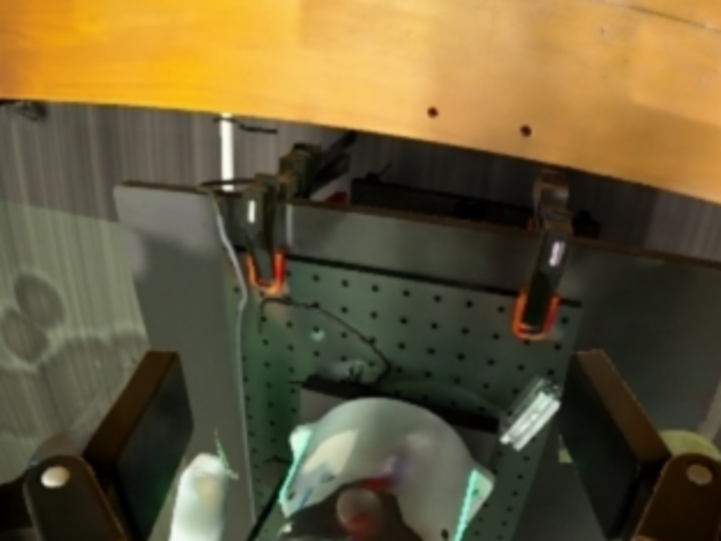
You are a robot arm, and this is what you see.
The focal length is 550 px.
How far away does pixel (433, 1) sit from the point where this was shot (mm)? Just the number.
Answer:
411
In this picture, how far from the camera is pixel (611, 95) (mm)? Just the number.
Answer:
401
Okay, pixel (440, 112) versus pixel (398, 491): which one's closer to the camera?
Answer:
pixel (398, 491)
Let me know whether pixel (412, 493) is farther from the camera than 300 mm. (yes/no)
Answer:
yes
